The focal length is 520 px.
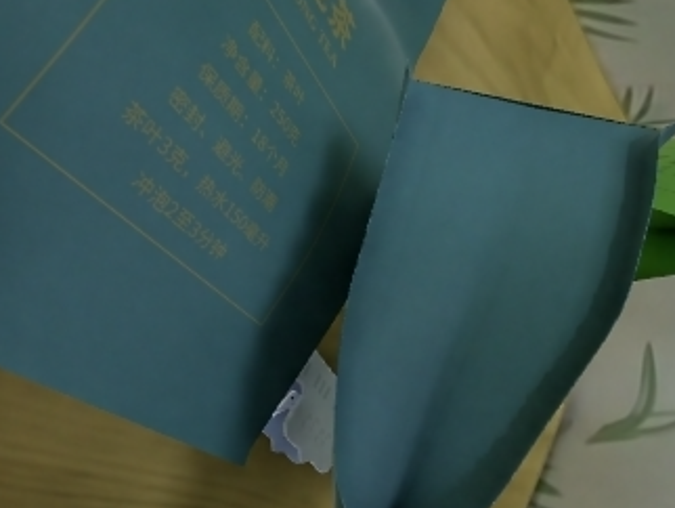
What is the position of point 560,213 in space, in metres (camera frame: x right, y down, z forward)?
(0.054, -0.009, 0.127)

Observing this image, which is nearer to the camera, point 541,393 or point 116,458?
point 541,393

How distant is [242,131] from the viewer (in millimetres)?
144

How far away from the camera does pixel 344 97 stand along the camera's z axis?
0.599 ft

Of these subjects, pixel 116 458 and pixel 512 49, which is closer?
pixel 116 458

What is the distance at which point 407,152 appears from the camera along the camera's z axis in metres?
0.14

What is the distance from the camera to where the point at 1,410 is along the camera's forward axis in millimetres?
175

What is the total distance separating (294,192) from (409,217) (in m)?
0.04

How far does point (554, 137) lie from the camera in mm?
134

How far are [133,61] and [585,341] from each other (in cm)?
11.7

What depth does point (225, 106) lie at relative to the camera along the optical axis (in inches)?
5.49

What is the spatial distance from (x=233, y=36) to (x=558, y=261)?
0.323 feet

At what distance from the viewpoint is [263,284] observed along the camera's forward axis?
6.22 inches

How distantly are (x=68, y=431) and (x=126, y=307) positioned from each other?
0.09 metres

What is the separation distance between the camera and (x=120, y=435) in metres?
0.20

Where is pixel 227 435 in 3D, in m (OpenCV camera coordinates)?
(-0.035, 0.060, 0.161)

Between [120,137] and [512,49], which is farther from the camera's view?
[512,49]

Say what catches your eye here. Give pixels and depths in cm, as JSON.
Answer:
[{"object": "teal tea bag pouch", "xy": [464, 286], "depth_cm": 12.6}]
